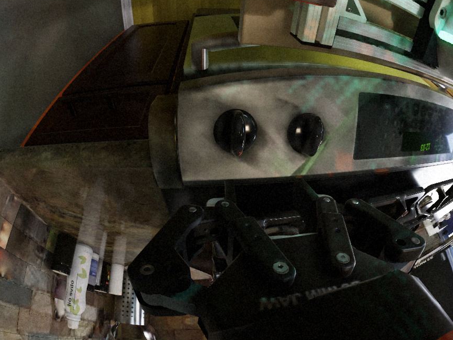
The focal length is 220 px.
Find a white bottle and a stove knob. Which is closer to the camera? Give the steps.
White bottle: at (76, 291), depth ≈ 31.7 cm
Stove knob: at (240, 130), depth ≈ 19.6 cm
Depths: 19.6 < 31.7
Answer: stove knob
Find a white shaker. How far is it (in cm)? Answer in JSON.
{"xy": [115, 272], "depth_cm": 49.2}
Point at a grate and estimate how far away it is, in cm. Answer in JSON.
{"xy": [375, 203], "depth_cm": 29.2}
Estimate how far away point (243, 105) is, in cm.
22.0
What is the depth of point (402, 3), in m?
0.15
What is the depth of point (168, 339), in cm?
51.0
